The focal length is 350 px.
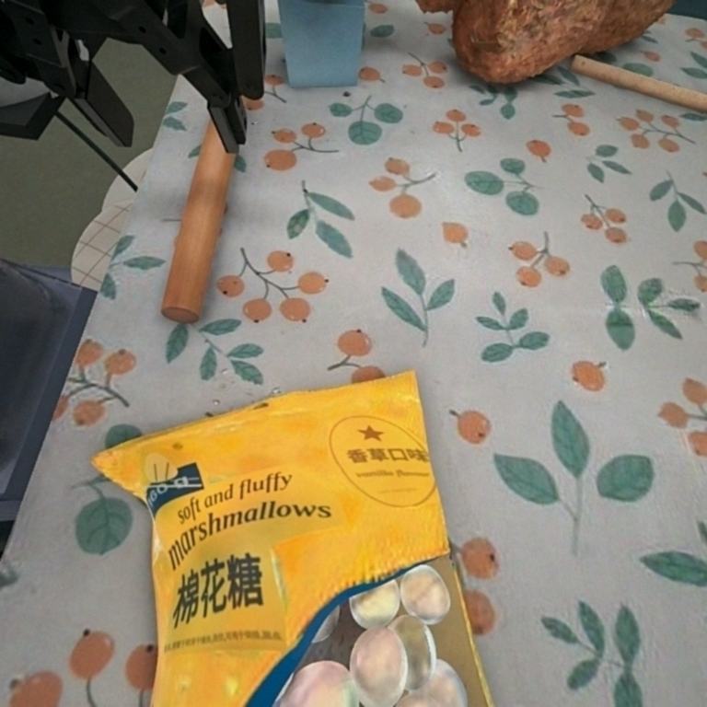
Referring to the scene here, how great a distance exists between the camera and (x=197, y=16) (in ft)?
0.50

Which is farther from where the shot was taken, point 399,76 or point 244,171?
point 399,76

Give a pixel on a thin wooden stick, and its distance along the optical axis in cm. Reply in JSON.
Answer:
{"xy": [641, 81], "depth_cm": 38.6}

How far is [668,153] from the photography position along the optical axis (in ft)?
1.18

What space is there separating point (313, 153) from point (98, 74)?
0.582 feet

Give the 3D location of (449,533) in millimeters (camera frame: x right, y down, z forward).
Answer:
(58, 109, 210)

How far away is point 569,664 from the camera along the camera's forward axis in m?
0.19

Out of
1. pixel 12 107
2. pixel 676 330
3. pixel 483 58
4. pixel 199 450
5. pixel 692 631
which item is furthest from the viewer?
pixel 483 58

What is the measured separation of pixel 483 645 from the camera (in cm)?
19.0

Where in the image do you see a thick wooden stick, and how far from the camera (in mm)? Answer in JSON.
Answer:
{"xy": [197, 217], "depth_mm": 256}

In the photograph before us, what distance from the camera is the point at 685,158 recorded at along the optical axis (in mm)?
358

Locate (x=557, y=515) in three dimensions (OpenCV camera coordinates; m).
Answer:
(0.128, 0.102, 0.218)

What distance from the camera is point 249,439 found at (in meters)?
0.18

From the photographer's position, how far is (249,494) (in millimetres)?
158

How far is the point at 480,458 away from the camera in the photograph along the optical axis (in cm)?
22.8

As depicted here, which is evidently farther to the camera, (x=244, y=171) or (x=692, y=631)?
(x=244, y=171)

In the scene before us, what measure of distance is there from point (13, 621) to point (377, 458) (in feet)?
0.68

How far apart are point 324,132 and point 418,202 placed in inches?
4.77

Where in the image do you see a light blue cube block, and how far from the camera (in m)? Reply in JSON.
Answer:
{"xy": [329, 43], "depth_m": 0.328}

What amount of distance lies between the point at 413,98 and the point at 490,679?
0.48m
